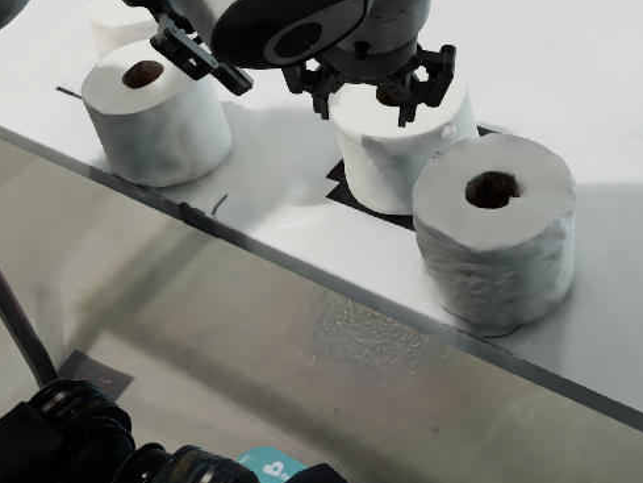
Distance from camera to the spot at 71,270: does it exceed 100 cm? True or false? true
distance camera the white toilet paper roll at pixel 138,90 about 108.2 cm
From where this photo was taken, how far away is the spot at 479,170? about 92.3 cm
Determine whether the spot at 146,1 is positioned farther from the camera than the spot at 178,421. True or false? false
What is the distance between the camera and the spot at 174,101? about 106.6 cm
